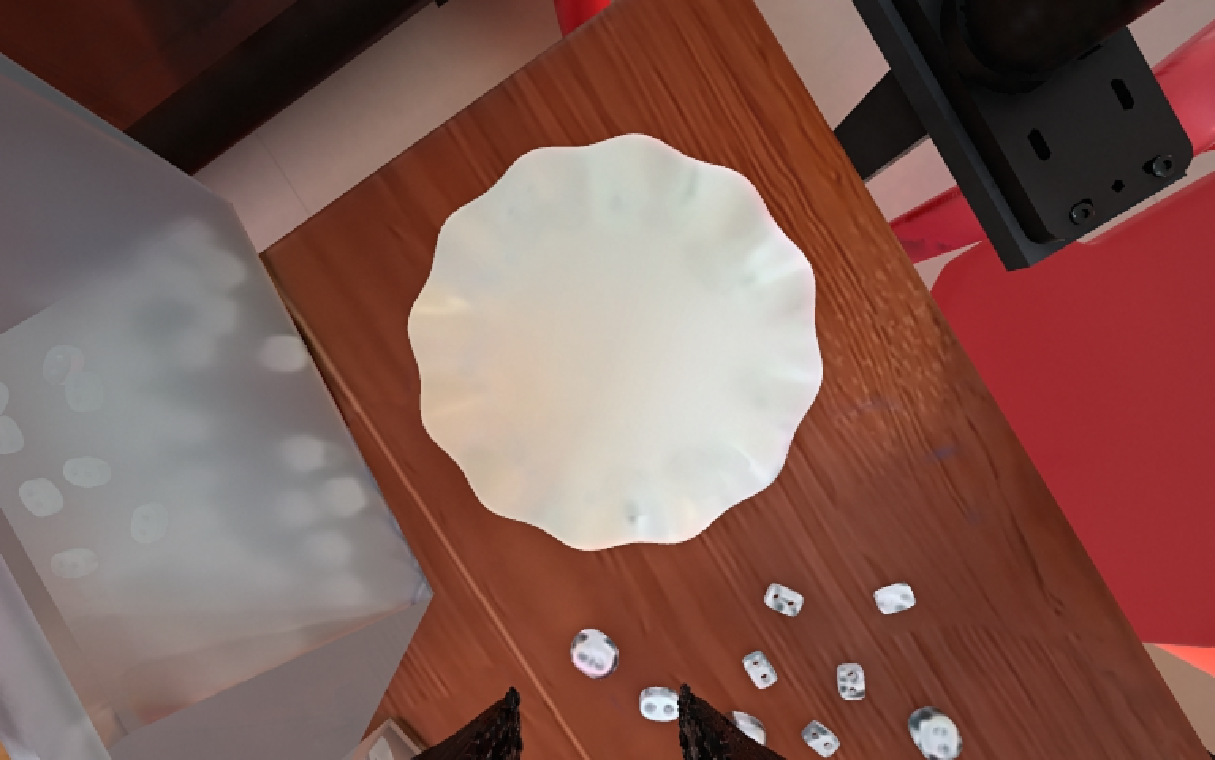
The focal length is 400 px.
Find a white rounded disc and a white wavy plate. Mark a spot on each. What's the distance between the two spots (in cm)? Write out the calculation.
White rounded disc: pixel (592, 654), depth ≈ 21.9 cm
White wavy plate: pixel (635, 418), depth ≈ 21.0 cm
Difference in the image plane ≈ 13.1 cm
Depth difference = 21.9 - 21.0 = 0.9 cm
Total distance = √(difference in the image plane² + depth difference²) = √(13.1² + 0.9²) = 13.1 cm
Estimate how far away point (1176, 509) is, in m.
0.33
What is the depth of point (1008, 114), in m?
0.18
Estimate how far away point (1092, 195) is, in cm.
18.4
